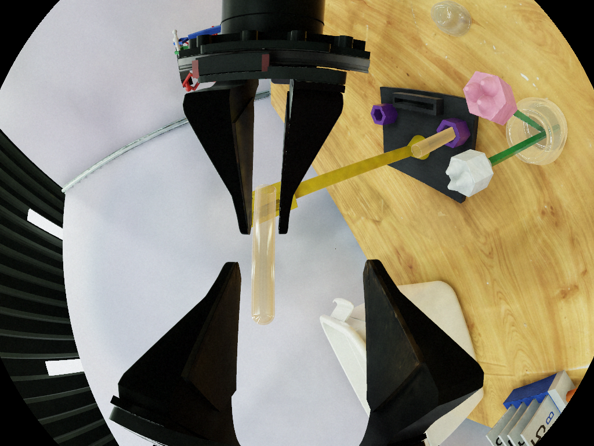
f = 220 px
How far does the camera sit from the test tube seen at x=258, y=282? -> 10.7 cm, roughly.
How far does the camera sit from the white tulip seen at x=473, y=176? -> 7.9 cm, roughly.
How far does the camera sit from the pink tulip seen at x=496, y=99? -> 5.1 cm, roughly.
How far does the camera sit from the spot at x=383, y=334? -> 8.2 cm, roughly.
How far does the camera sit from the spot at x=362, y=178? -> 42.2 cm, roughly.
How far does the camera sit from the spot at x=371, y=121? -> 32.4 cm, roughly.
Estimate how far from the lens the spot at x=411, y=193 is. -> Somewhere near 30.8 cm.
